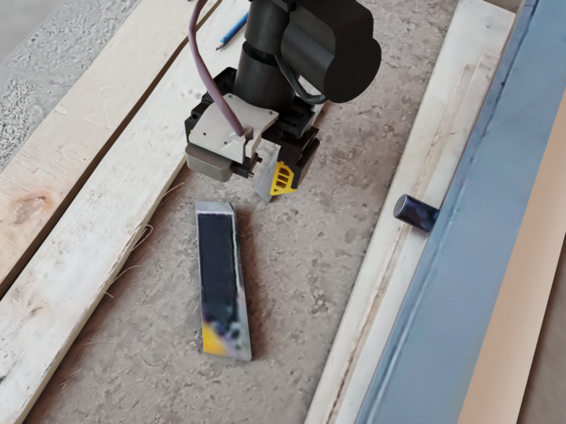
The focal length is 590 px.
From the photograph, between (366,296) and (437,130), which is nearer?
(366,296)

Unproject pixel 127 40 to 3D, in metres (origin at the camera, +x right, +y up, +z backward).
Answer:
(-0.194, 0.214, -0.736)

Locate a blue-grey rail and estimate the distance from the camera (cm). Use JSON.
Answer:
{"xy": [447, 308], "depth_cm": 57.5}

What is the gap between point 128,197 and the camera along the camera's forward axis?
0.646 metres

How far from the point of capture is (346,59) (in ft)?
1.448

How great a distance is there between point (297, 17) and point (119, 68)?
1.115 ft

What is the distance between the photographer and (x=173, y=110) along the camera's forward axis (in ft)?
2.300

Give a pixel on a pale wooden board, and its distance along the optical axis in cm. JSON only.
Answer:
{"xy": [108, 227], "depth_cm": 62.9}

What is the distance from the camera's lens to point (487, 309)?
0.580 meters

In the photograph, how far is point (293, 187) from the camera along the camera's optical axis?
0.579 metres

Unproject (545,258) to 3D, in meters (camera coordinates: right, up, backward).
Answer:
(0.305, -0.054, -0.685)

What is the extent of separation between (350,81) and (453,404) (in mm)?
305

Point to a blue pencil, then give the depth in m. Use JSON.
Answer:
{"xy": [241, 24], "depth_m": 0.763}

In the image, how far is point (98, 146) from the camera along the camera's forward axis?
0.668 m

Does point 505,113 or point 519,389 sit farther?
point 505,113

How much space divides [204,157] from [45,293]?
233 millimetres

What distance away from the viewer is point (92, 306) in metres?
0.599

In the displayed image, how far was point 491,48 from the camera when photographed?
80.9 cm

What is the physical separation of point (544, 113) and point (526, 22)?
0.139m

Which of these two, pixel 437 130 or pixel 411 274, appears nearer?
pixel 411 274
